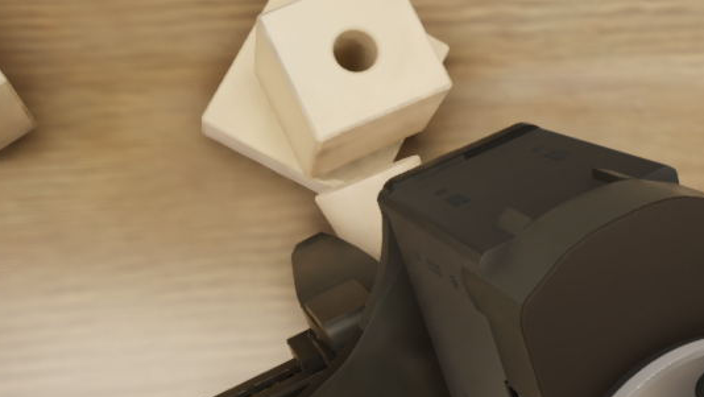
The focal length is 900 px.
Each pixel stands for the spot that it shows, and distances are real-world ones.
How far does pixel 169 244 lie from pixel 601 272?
0.13 meters

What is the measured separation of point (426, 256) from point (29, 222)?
0.12 m

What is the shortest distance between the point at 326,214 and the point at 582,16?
0.10 m

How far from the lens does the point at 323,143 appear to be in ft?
0.59

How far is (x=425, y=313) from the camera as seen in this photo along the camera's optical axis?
0.14 meters

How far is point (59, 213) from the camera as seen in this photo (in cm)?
20.9

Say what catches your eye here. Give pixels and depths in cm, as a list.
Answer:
- wooden cube (332, 73): 18.3 cm

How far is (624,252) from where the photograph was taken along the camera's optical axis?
97mm

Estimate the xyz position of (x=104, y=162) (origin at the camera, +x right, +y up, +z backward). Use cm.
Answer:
(-5.6, 0.8, -21.2)

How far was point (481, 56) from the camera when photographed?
0.23m

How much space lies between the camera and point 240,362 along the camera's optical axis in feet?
0.67

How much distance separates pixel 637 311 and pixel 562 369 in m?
0.01

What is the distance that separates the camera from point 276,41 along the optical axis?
0.18m

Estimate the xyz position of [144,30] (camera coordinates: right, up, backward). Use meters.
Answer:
(-0.049, 0.040, -0.221)

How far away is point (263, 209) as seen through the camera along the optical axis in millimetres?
214
